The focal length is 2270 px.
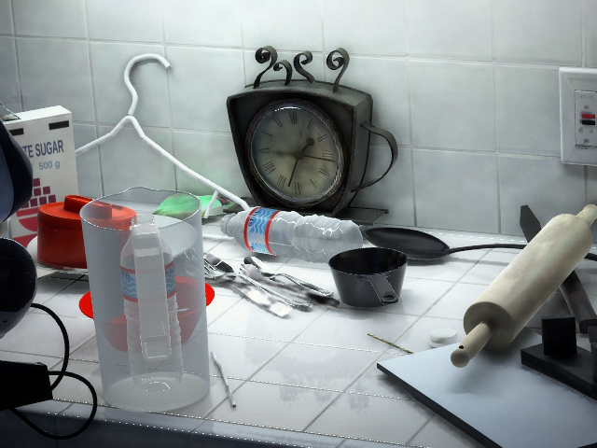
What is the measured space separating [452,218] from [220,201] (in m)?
0.316

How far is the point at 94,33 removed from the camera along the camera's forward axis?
2.929 m

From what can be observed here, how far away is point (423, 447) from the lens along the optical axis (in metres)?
2.226

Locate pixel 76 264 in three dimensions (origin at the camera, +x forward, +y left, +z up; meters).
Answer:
(2.704, 0.264, -0.048)

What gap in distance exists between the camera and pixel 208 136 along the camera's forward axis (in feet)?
9.539

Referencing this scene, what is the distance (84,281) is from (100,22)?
377 mm

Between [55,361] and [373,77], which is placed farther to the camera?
[373,77]

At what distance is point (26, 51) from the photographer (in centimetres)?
298.3

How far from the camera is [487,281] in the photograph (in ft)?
8.688

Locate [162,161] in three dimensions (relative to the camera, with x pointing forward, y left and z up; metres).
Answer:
(2.949, 0.176, 0.081)

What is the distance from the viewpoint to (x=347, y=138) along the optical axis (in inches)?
109.02

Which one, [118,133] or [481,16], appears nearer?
[481,16]

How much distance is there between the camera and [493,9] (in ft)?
8.807

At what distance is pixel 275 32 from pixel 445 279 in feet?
1.296

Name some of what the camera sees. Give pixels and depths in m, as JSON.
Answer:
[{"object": "black stand", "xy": [568, 358], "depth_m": 2.341}, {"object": "black measuring cup", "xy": [353, 271], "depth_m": 2.646}, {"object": "translucent plastic pitcher", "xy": [153, 322], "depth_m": 2.249}, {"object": "clock", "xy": [282, 128], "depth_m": 2.790}, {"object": "wooden rolling pin", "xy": [568, 243], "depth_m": 2.563}, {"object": "black serving spoon", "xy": [417, 240], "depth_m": 2.757}]

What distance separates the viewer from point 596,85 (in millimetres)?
2653

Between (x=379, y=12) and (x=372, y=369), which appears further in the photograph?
(x=379, y=12)

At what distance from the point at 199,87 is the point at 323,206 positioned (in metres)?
0.231
